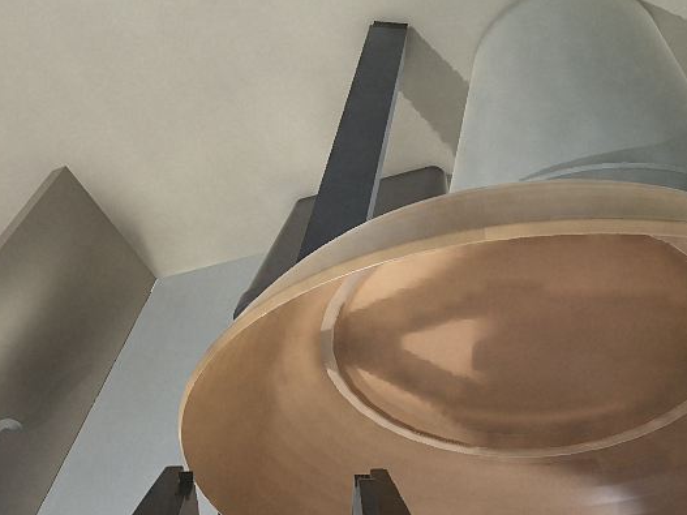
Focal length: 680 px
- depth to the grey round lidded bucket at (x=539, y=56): 31 inches
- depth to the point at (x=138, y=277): 57 inches
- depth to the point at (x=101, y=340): 51 inches
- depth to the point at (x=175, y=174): 51 inches
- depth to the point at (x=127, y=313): 55 inches
